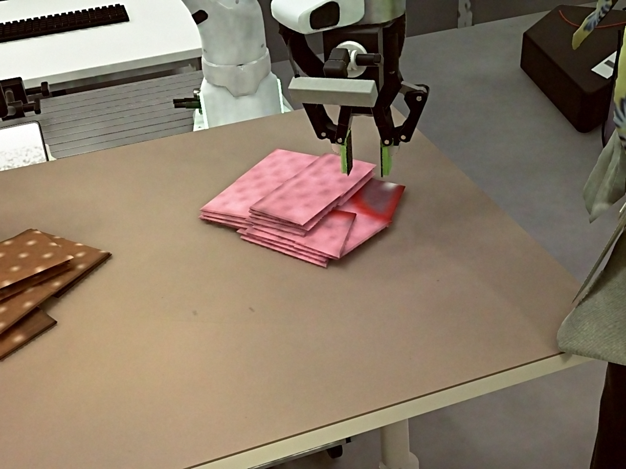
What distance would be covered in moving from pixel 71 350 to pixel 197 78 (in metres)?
0.99

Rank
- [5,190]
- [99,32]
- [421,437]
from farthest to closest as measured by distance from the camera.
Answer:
[99,32], [421,437], [5,190]

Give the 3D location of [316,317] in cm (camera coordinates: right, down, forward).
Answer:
(0.3, 8.1, 71.5)

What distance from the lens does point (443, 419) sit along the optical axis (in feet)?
5.68

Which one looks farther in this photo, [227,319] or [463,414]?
[463,414]

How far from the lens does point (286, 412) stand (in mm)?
618

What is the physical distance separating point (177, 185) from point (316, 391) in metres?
0.41

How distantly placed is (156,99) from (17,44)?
2.224 feet

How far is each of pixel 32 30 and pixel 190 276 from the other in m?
1.48

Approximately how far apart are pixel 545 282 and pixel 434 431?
1057 millimetres

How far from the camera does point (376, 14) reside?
0.69 metres

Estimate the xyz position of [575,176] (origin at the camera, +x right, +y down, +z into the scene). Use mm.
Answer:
(930, -205, 2590)

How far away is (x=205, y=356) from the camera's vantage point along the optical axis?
0.68m

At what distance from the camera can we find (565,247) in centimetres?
225.3

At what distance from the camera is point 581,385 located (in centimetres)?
179.0

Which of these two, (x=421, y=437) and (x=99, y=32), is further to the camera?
(x=99, y=32)

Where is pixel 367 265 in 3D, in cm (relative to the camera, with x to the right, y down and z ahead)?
(5.7, 3.3, 77.8)

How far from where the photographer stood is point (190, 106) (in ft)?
4.32

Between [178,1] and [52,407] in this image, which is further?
[178,1]

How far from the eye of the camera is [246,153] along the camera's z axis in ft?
3.30

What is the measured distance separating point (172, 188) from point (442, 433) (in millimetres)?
1037

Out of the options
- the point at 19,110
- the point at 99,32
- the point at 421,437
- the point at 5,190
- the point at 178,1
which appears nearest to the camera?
the point at 5,190

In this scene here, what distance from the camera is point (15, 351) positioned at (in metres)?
0.71
